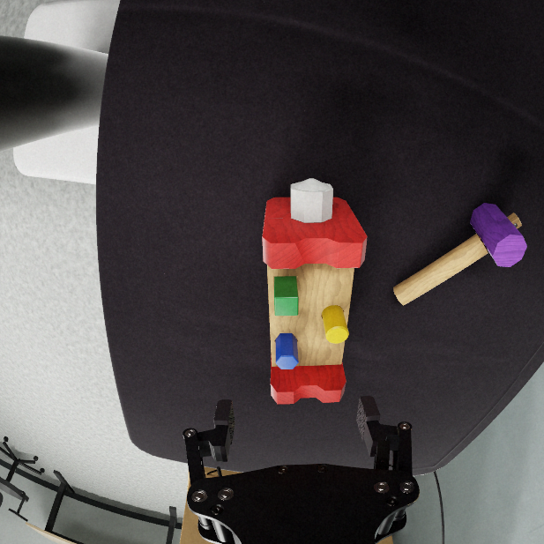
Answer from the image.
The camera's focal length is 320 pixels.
Input: At what distance from the camera does the square peg at [286, 286] appear? Reply in plain English.
Output: The square peg at [286, 286] sits about 0.204 m away.
Input: Estimate the camera's range to the round peg at [331, 327]. Reply in plain English.
Output: Maybe 0.206 m.
Input: Find which of the bar at [306, 199] and the handle at [450, 261] lies farther from the camera. Reply in plain English.
Output: The handle is more distant.
